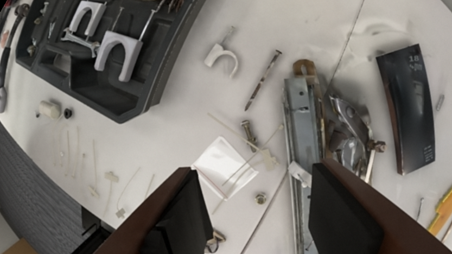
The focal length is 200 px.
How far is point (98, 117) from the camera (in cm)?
21.5
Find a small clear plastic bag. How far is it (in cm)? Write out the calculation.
Location: (217, 170)
Edge pixels: (204, 150), (235, 181)
Size in the image = √((235 − 204)² + (181 − 150)²) = 44 px
Actual size ≈ 5.0 cm
Distance = focal length × actual size / size in the image = 200 × 5.0 / 44 = 22.7 cm
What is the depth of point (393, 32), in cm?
18.8
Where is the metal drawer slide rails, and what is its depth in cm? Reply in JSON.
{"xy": [295, 90], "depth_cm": 19.3}
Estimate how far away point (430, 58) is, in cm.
19.2
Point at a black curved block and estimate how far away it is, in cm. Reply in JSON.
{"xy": [412, 88], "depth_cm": 19.1}
